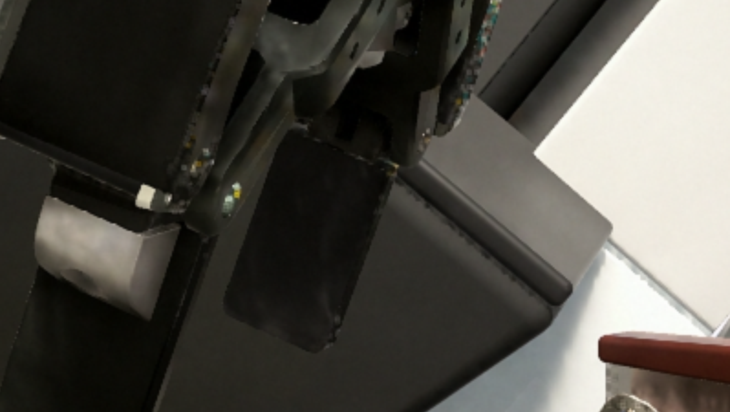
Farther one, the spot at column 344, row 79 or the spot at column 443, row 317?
My answer is the spot at column 443, row 317.
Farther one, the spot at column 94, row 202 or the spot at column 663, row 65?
My answer is the spot at column 663, row 65.
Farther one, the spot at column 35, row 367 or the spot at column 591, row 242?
My answer is the spot at column 591, row 242.
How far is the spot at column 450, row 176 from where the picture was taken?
About 1.54 m from the camera.
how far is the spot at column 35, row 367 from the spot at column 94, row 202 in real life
Somewhere around 0.03 m.
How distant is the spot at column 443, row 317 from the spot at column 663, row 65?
Just about 0.37 m.
